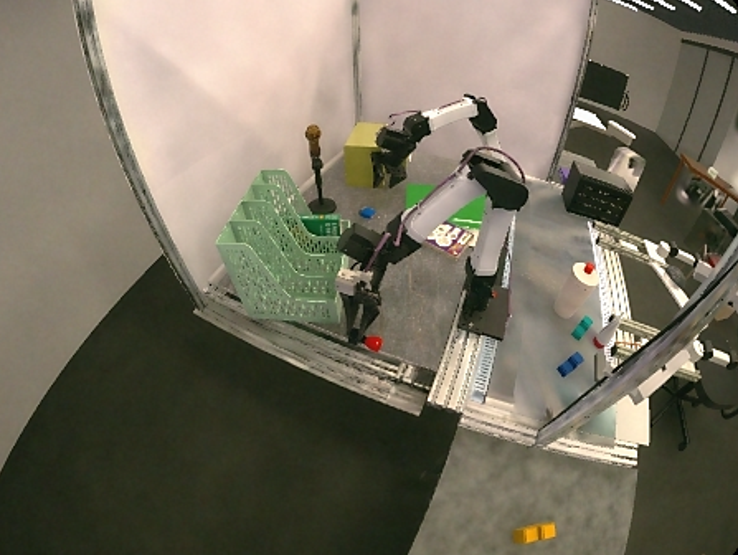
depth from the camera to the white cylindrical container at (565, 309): 0.786m
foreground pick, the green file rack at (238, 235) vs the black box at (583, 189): the green file rack
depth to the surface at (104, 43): 0.360m
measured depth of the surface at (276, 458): 1.225m
